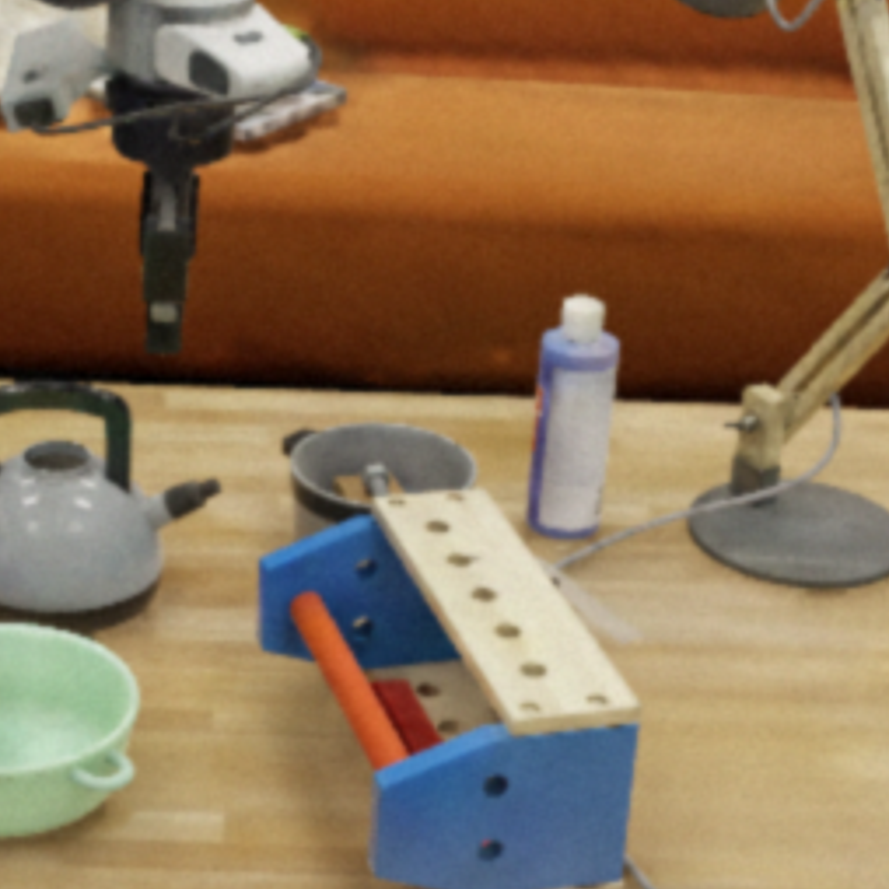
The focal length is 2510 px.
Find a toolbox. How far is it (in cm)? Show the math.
Location: (502, 803)
Edge pixels: (368, 762), (598, 647)
Size in pixels = √((598 − 368)² + (762 − 647)²) = 257 px
True size ≈ 13.7 cm
Distance from the camera = focal length × true size ÷ size in pixels = 2510 × 13.7 ÷ 257 = 133.8 cm
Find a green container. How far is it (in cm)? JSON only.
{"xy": [85, 715], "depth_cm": 147.3}
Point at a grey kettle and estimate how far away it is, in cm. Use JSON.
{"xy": [78, 509], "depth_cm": 156.7}
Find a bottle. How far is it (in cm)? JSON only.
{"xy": [575, 404], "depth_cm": 166.2}
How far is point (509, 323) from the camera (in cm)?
340.4
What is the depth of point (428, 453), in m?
1.720
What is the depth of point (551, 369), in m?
1.662
